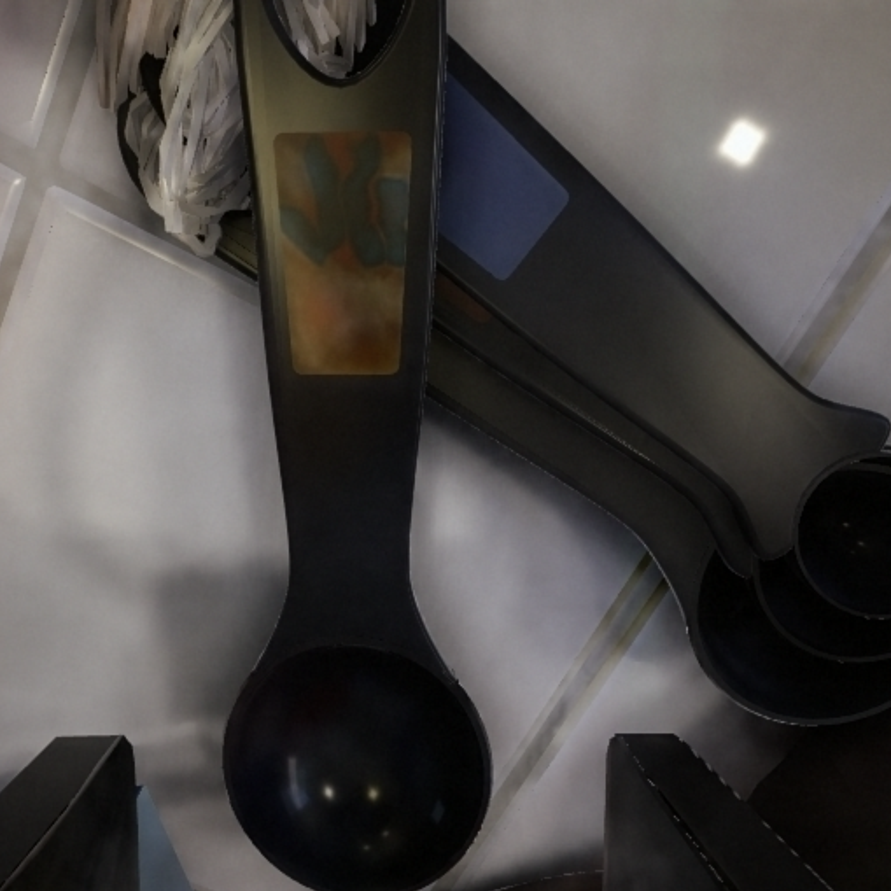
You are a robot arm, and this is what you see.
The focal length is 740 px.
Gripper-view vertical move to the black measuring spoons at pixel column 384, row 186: up
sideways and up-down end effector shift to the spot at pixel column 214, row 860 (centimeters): left: 3, down: 4
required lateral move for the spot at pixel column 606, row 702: right
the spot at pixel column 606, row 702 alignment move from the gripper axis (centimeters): right: 4, down: 1
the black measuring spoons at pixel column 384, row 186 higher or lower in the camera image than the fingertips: higher
